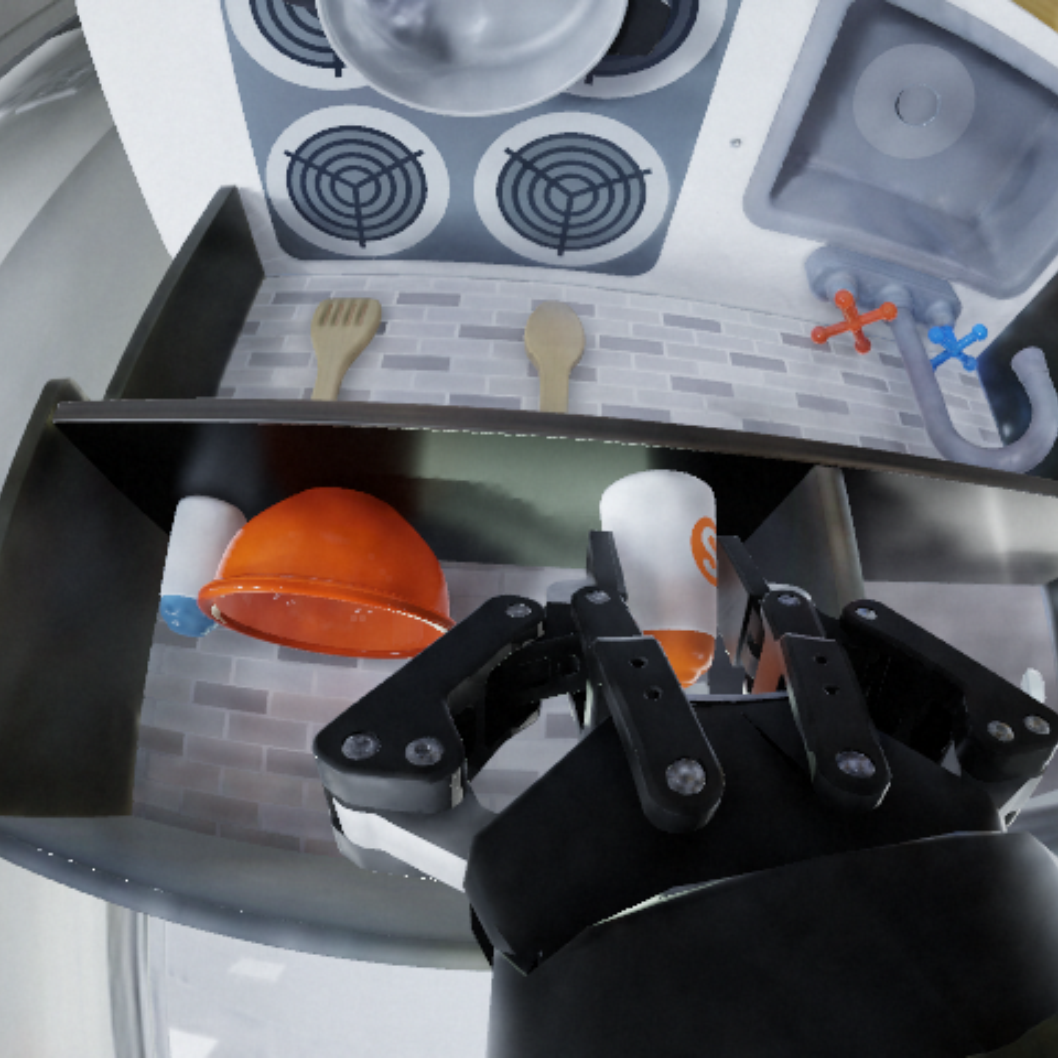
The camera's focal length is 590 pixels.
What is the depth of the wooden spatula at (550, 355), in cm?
36.1
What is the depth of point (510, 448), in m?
0.20
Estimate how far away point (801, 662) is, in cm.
9.7
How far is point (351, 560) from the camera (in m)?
0.19
